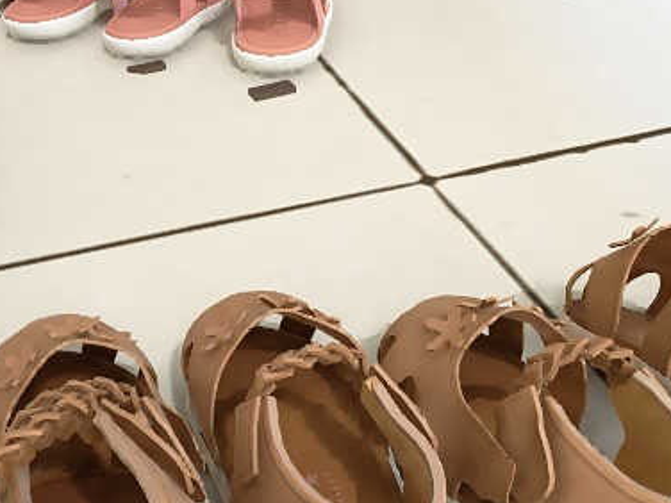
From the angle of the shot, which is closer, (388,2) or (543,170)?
(543,170)

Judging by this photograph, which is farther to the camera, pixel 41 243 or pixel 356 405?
pixel 41 243

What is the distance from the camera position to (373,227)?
42.7 cm

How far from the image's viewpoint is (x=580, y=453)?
239 mm

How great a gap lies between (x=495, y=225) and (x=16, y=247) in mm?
235

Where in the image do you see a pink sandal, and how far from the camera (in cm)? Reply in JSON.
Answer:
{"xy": [265, 43], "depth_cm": 54.7}

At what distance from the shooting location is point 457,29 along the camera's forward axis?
2.018 ft

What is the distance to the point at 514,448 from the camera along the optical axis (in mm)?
254

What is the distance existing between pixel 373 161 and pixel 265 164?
0.06m

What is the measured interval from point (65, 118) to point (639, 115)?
0.34 metres

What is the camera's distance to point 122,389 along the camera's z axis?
24.6 cm

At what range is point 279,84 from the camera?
535 mm

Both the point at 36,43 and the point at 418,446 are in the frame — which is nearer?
the point at 418,446

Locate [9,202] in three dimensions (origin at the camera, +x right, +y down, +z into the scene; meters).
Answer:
(-0.169, -0.026, 0.433)

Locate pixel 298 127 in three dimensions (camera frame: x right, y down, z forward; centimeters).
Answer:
(-2.2, -7.1, 50.3)

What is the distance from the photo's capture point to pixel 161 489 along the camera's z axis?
171 millimetres

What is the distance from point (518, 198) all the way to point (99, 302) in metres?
0.22

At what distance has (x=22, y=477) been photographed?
0.22 meters
